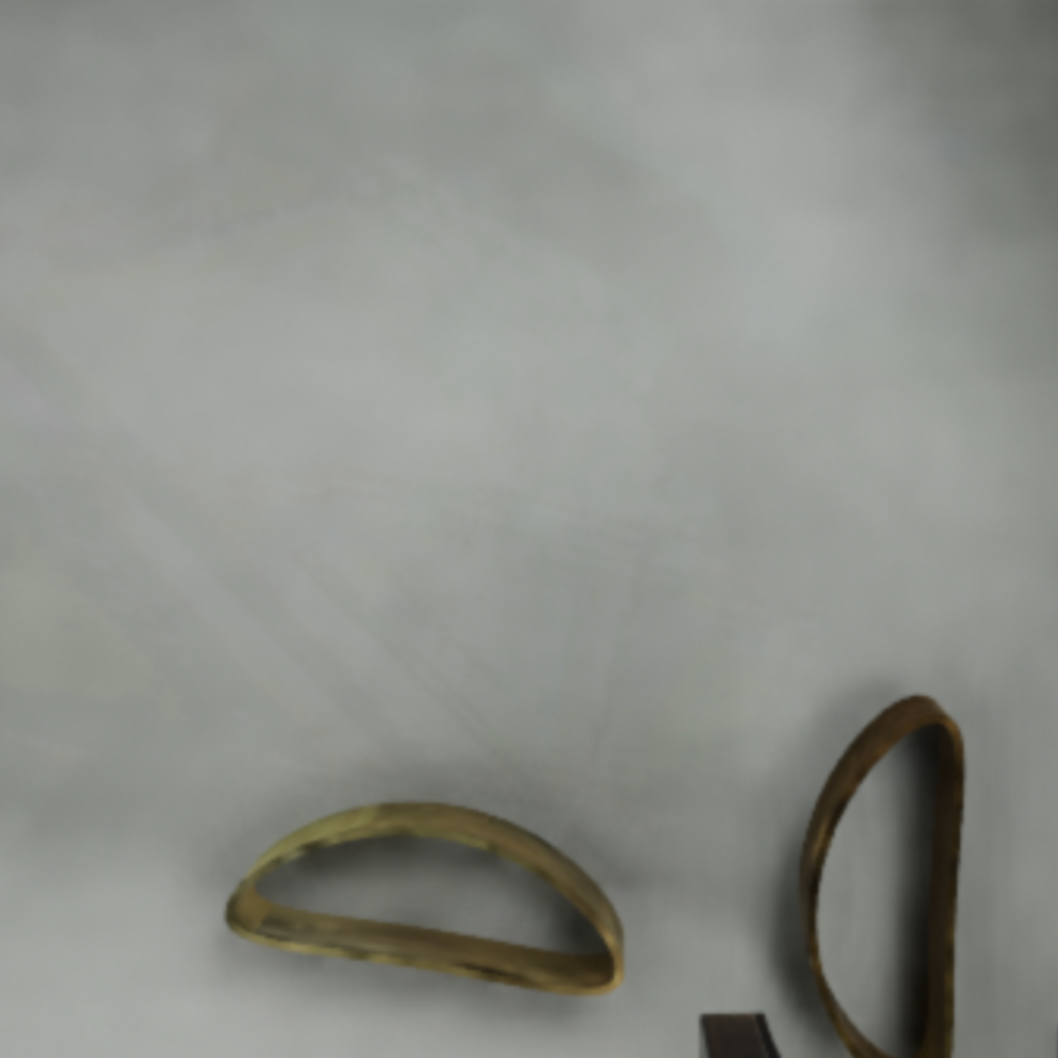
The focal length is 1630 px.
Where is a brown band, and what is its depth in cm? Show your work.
Location: (281, 921)
Endpoints: (258, 859), (619, 917)
Apparent span = √((619 - 258)² + (917 - 859)²) = 366 px
Actual span ≈ 4.8 cm
Depth = focal length × actual span / apparent span = 1630 × 4.8 / 366 = 21.4 cm
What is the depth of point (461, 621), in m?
0.21
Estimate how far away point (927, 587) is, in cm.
21.0
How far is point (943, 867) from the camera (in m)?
0.21
